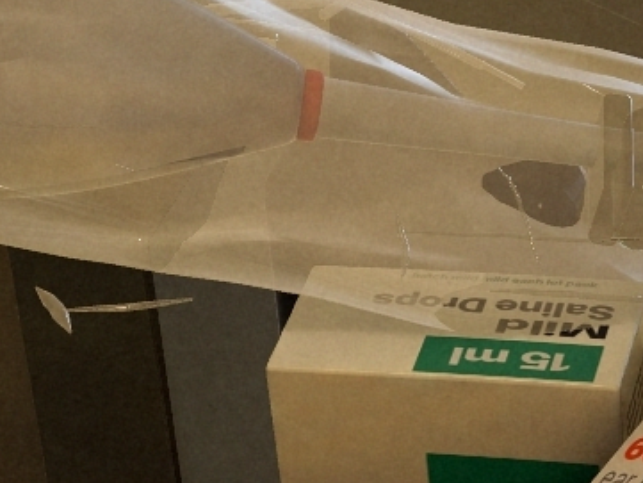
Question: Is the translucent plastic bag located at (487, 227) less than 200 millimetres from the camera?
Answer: no

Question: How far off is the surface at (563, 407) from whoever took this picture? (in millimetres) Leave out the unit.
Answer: 369

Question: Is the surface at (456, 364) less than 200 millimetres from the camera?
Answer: no

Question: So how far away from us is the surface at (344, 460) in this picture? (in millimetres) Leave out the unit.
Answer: 381

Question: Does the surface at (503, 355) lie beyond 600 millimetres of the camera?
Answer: no

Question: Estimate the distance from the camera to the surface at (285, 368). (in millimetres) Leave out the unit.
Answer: 375

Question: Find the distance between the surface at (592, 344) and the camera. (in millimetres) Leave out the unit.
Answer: 373

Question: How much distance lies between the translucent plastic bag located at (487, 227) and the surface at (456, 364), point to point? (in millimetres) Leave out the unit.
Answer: 20

